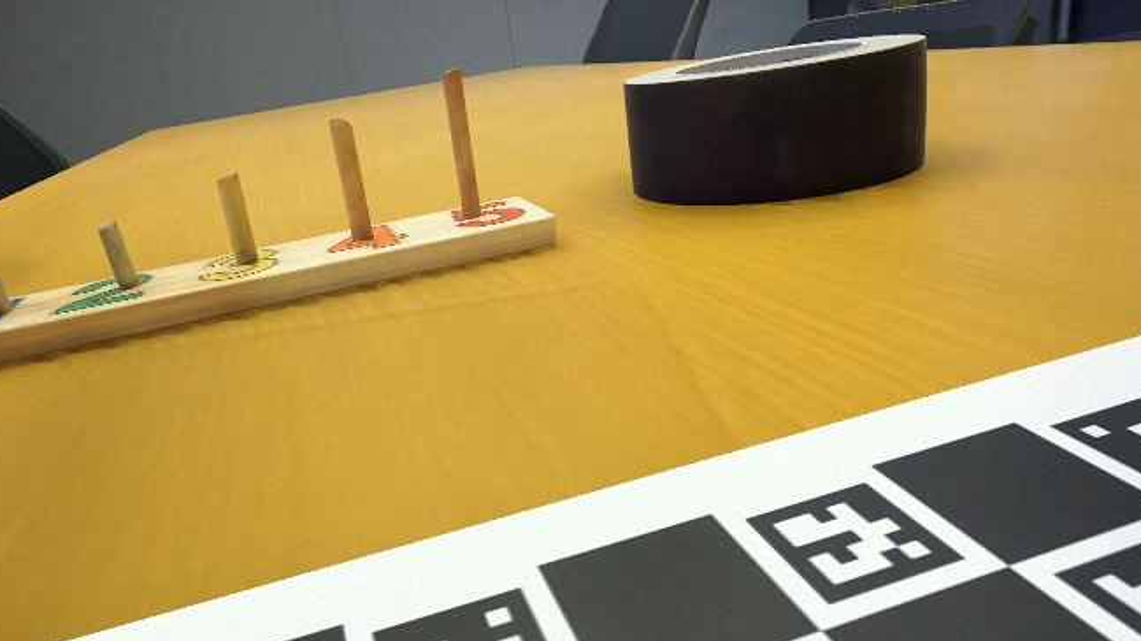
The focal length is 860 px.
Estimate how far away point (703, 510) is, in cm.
9.4
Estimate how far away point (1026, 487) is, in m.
0.090
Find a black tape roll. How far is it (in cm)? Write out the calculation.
Location: (724, 153)
Edges: (628, 143), (926, 106)
Apparent span = √((926 - 628)² + (143 - 106)²) = 300 px
Actual span ≈ 11.3 cm
Depth = focal length × actual span / apparent span = 860 × 11.3 / 300 = 32.4 cm
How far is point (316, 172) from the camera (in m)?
0.642
